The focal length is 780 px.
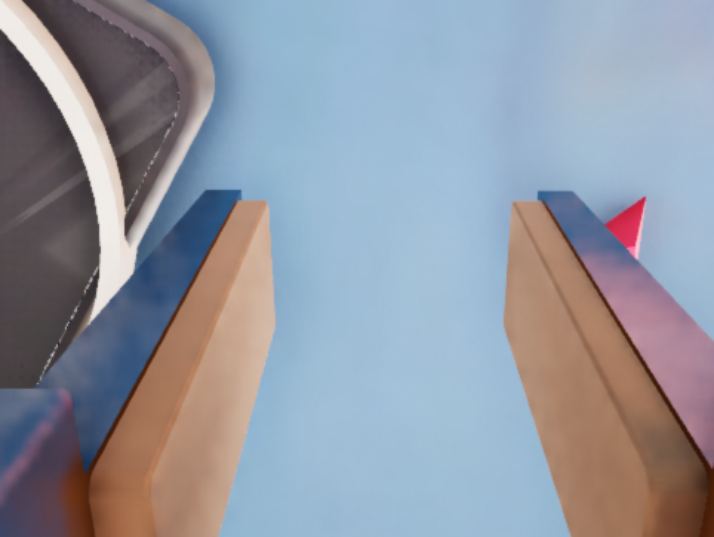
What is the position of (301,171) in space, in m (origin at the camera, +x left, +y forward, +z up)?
(0.009, 0.121, 0.015)

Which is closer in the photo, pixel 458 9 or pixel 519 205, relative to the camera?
pixel 519 205

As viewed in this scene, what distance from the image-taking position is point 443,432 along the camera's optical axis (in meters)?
0.14

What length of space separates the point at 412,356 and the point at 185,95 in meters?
0.06

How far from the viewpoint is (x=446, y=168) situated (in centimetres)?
12.0

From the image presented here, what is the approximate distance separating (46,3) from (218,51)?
2.3cm

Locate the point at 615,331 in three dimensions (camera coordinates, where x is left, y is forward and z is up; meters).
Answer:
(-0.018, 0.054, -0.004)

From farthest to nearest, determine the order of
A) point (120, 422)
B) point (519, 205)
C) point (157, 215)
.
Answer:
1. point (157, 215)
2. point (519, 205)
3. point (120, 422)

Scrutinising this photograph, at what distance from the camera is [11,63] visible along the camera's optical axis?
0.10 meters

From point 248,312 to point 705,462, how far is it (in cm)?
4.1

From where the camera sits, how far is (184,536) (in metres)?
0.05

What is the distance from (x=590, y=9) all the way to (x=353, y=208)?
4.6 centimetres

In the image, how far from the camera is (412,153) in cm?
12.0

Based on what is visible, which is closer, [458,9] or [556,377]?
[556,377]

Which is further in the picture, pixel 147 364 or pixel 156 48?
pixel 156 48

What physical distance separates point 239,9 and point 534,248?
0.06 meters

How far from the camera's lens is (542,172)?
0.395 feet

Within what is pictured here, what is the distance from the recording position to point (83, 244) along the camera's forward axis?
11.3cm

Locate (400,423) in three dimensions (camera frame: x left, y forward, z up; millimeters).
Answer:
(-8, 141, -28)

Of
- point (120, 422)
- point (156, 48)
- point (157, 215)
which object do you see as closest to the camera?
point (120, 422)

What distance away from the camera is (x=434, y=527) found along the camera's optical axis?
0.493 ft

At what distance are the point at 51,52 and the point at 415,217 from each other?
0.186ft

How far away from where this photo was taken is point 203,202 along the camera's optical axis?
0.260 feet
